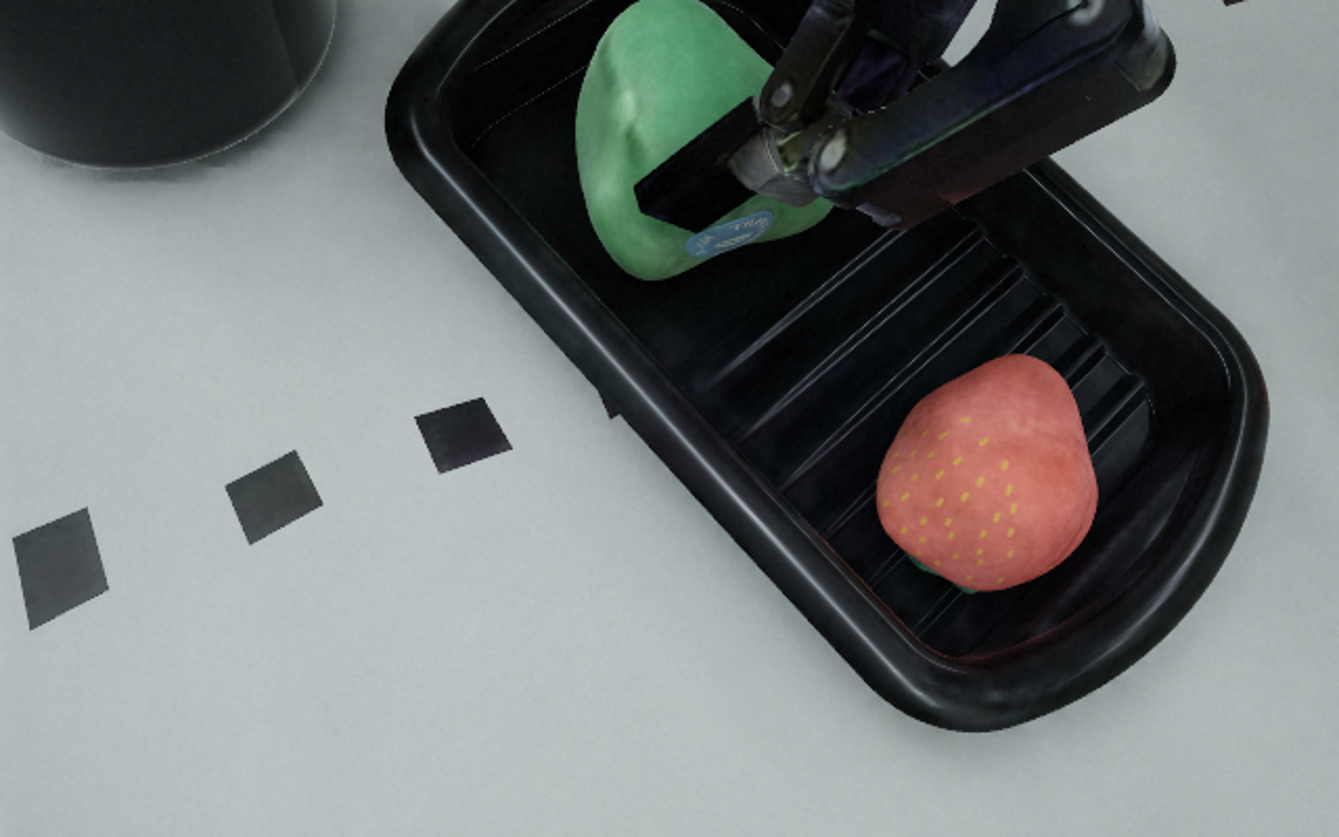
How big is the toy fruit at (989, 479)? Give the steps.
Actual size ≈ 5.1 cm
Opposite edges: (887, 531), (1083, 433)
Apparent size = sqrt((1083 - 887)^2 + (531 - 433)^2) = 219 px
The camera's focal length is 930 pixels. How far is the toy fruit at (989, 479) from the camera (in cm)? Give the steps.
Distance = focal length * actual size / apparent size = 930 * 5.1 / 219 = 21.7 cm
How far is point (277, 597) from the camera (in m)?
0.231
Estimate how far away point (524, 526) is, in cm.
24.6
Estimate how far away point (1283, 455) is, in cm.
28.6
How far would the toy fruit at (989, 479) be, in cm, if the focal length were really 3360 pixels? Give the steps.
Distance = focal length * actual size / apparent size = 3360 * 5.1 / 219 = 78.2 cm
